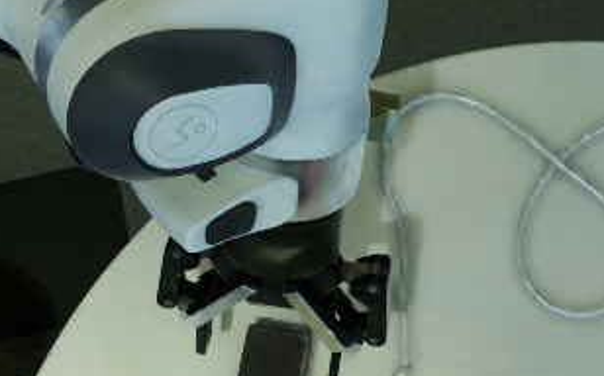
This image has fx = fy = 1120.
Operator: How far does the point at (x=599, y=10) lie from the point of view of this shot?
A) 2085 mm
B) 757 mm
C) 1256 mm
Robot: A
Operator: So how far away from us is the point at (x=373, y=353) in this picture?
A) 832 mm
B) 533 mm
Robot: A
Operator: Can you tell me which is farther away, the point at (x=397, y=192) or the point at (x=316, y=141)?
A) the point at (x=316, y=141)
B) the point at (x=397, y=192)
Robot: B
